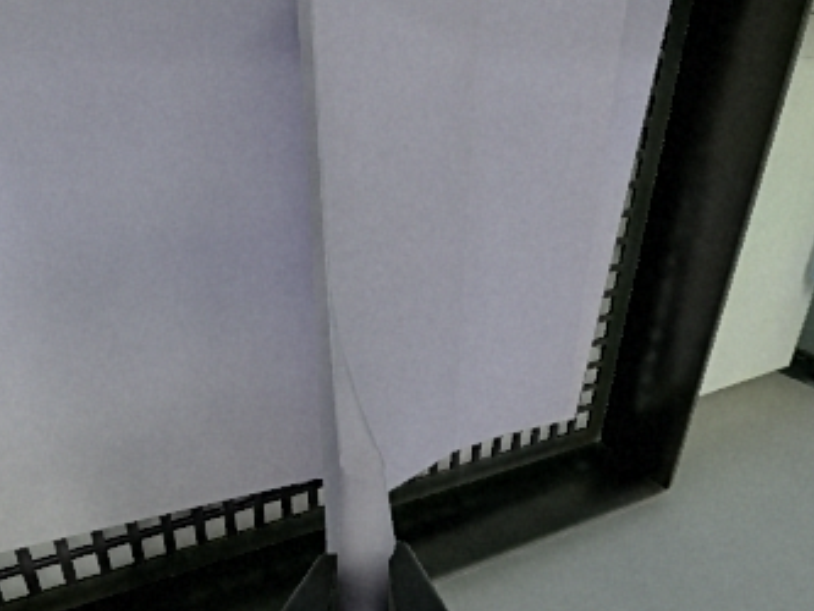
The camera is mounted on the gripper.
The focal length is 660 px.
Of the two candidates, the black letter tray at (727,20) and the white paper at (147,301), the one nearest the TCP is the white paper.
